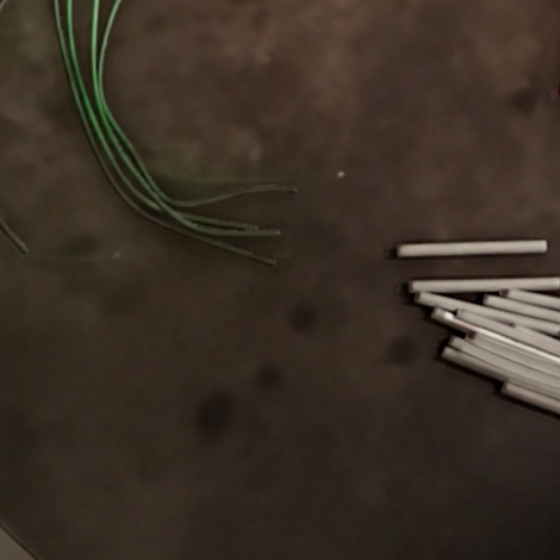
estimated depth of the spot at <97, 453>: 0.88 m.
lens-to-green wire located at <293, 190> distance: 0.89 m.
the white tube located at <437, 313> z-depth: 0.87 m.
the spot at <238, 464> depth estimate: 0.87 m.
direct distance the white tube located at <437, 313>–the green wire located at <293, 190>: 0.08 m.
depth of the spot at <131, 456>: 0.88 m.
